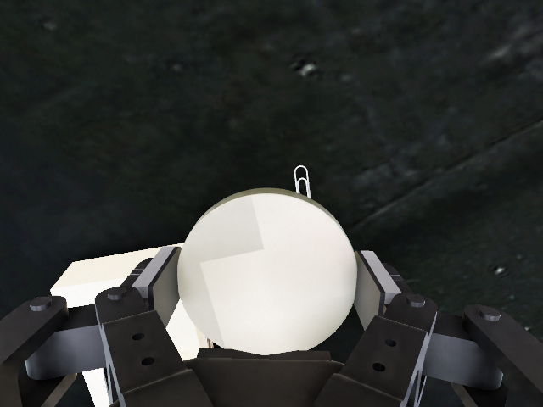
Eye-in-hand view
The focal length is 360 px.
Prompt: Estimate the distance between the camera and the surface at [422, 400]. (Unit: inches)
Response: 9.7 inches.

Prompt: Can you tell how far the surface at [331, 290] is from the camera? (Unit: inches)
Response: 5.7 inches.

Prompt: Please tell me whether the round lid located at [263, 289] or the surface at [351, 356] is farther from the camera.
Response: The round lid located at [263, 289].

Prompt: Measure the straight-line distance from the surface at [422, 400] to the round lid located at [263, 289]. (Unit: inches)
Response: 7.0 inches.

Prompt: Tell me: the surface at [76, 225] or the surface at [269, 308], which is nearer the camera?
Response: The surface at [269, 308].

Prompt: Need depth of the surface at [187, 106] from the camera. (Unit: inches)
Response: 7.7 inches.

